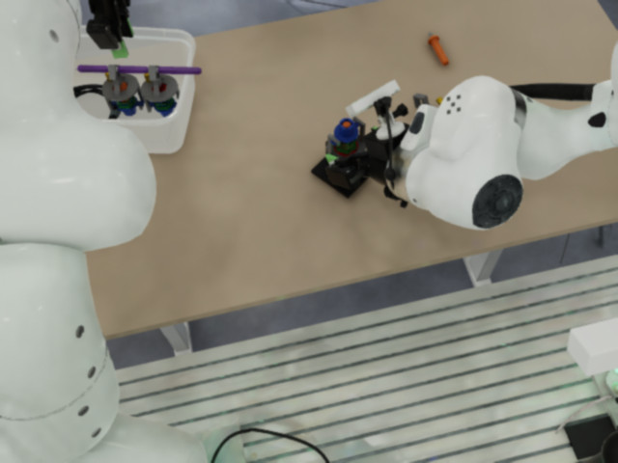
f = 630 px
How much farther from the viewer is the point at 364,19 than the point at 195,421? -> 0.241 metres
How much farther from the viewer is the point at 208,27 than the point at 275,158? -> 1.389 metres
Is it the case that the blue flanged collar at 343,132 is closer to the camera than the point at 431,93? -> yes
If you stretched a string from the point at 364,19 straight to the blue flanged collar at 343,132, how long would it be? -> 0.403 metres
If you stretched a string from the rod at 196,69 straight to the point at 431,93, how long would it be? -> 0.435 metres
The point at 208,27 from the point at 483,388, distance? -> 1.940 metres
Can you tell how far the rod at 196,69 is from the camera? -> 1.053 metres
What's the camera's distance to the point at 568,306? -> 1.105 metres
